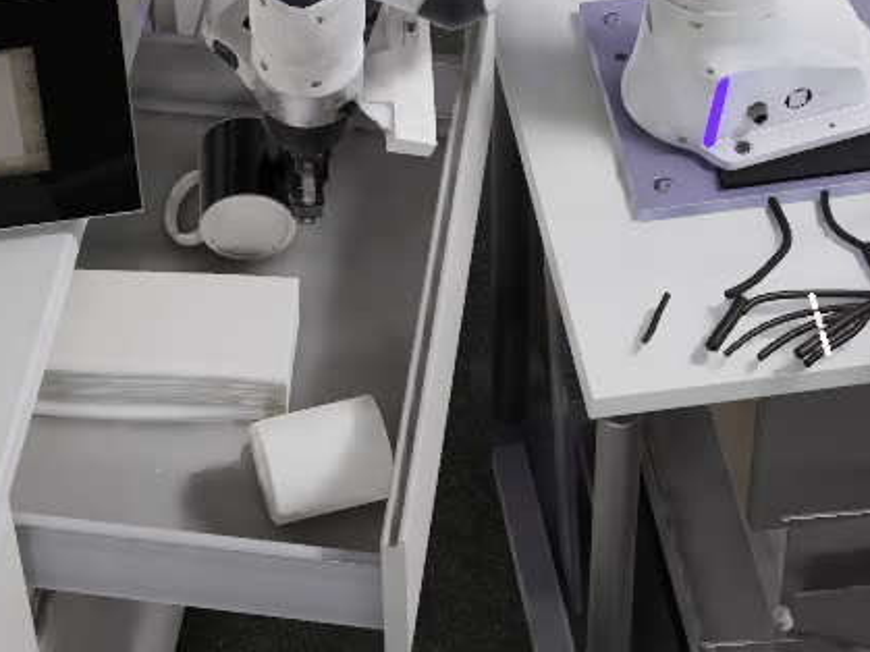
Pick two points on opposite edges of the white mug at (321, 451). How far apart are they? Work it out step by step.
Real size ≈ 8.0 cm
Edges: (311, 409), (336, 510)
Size in the image = √((336 − 311)² + (510 − 409)²) = 104 px
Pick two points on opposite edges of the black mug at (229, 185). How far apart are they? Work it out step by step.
Real size ≈ 11.8 cm
Edges: (229, 118), (229, 256)
Size in the image = 256 − 118 = 138 px
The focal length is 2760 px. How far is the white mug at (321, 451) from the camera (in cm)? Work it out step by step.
Distance = focal length × real size / size in the image = 2760 × 8.0 / 104 = 212.3 cm
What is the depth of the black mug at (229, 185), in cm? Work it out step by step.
Distance = focal length × real size / size in the image = 2760 × 11.8 / 138 = 236.0 cm
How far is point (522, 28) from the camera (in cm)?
244.1
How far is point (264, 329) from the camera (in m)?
2.227
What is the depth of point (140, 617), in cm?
255.9
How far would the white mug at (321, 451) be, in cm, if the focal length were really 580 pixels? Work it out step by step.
Distance = focal length × real size / size in the image = 580 × 8.0 / 104 = 44.6 cm
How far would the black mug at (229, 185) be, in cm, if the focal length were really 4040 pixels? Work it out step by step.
Distance = focal length × real size / size in the image = 4040 × 11.8 / 138 = 345.4 cm
